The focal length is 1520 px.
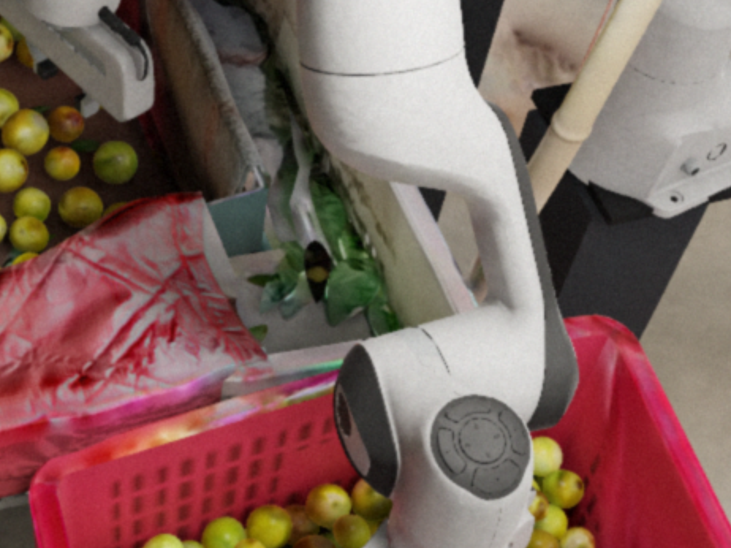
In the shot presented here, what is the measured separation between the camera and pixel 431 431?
1.01 m

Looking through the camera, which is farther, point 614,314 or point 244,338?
point 614,314

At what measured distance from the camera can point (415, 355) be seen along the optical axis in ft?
3.53

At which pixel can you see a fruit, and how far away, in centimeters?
(60, 122), 144.8 centimeters

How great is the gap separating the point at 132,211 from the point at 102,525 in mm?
265

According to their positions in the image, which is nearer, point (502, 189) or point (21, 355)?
point (502, 189)

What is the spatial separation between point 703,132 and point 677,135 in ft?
0.11

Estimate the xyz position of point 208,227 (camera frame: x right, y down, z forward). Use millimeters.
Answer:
(-138, -41, 1334)

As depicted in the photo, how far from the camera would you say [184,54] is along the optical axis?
1510 mm

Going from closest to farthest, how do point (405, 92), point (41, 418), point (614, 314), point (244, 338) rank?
point (405, 92) → point (41, 418) → point (244, 338) → point (614, 314)

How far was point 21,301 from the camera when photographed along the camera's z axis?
1.23 metres

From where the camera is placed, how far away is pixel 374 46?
0.95 m

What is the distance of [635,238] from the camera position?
1489mm

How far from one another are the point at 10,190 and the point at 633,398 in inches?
23.42

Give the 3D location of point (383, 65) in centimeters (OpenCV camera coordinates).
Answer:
(1.1, -13.1, 95.6)

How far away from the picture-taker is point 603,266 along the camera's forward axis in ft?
4.95

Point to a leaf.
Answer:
(352, 295)

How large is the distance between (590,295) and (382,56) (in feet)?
2.14

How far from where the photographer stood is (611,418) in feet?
4.41
